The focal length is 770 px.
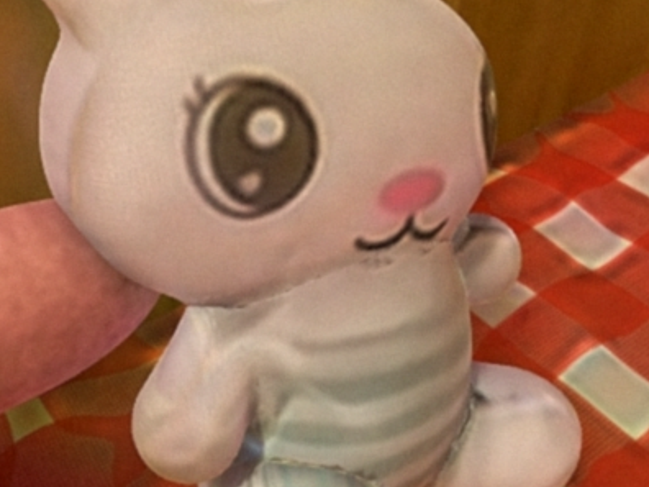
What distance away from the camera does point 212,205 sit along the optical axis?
14.7 centimetres

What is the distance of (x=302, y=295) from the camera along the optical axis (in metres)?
0.17

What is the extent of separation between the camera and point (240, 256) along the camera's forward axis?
15.6cm

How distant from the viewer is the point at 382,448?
179 millimetres

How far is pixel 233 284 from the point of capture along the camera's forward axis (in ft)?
0.53

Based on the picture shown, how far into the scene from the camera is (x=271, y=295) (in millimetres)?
167

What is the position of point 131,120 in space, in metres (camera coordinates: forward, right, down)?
(0.141, -0.037, -0.023)

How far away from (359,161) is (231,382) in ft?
0.17

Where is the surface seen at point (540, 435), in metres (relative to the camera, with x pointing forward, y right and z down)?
(0.207, 0.050, 0.046)

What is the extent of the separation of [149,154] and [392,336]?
0.215 feet

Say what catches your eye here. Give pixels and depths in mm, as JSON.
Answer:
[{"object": "white rabbit toy", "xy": [226, 154], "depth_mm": 144}]

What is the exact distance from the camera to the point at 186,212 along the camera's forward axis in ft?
0.48

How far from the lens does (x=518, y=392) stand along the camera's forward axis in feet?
0.69
